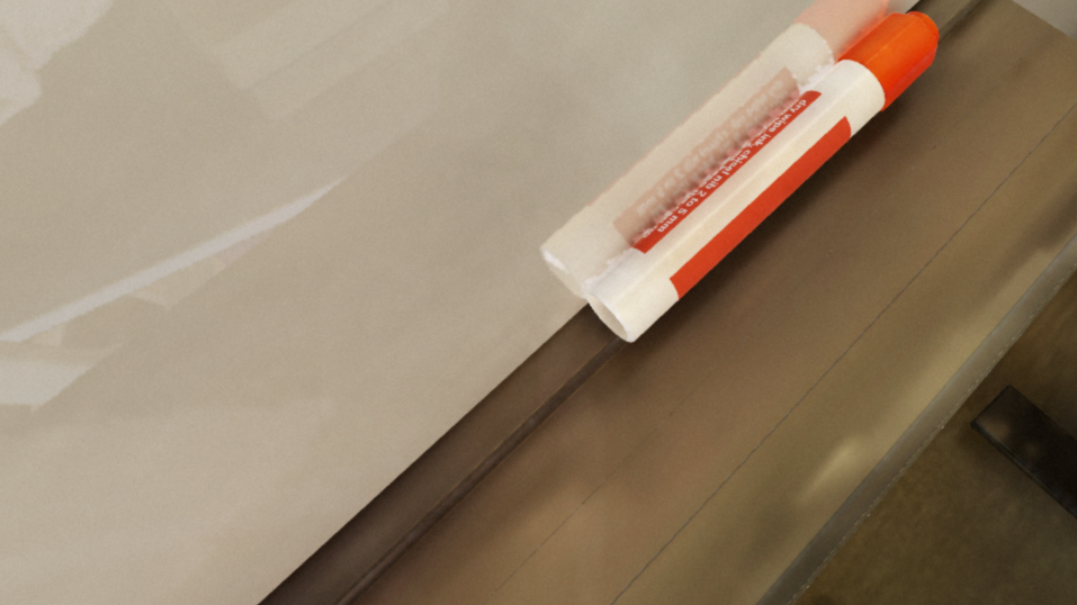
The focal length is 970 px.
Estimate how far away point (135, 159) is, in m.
0.105
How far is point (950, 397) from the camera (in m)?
0.234
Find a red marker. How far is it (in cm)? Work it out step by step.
Pixel: (654, 260)
Opposite edges: (603, 320), (870, 72)
Size in pixels = √((870 - 603)² + (320 - 72)²) = 364 px
True size ≈ 9.2 cm
Depth = focal length · true size / size in pixels = 970 · 9.2 / 364 = 24.5 cm
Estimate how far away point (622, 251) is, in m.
0.230
